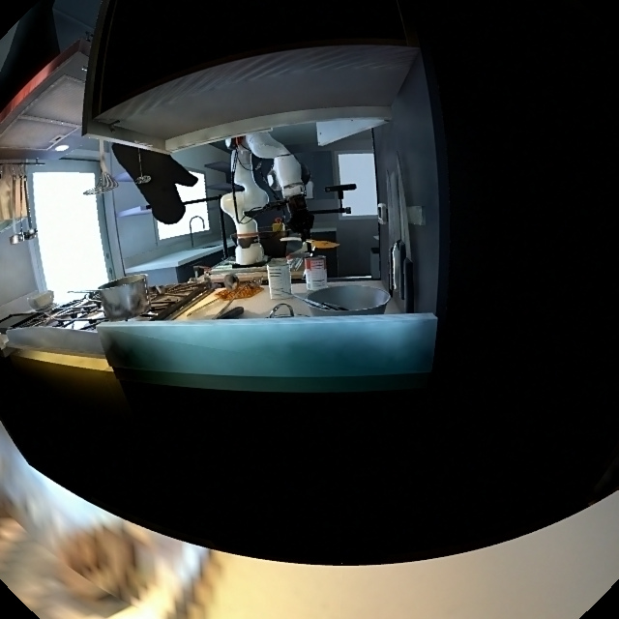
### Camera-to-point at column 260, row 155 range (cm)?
112.4 cm.

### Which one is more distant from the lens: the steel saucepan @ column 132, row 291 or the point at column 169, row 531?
The point at column 169, row 531.

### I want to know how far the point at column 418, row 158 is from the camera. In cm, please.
42.9 cm.

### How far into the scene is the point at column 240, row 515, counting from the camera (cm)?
68.9 cm.

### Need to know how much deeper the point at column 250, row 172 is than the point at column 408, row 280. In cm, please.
78.0 cm.

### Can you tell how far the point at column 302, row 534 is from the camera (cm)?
69.5 cm.

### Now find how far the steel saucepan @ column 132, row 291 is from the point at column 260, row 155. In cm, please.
82.5 cm.

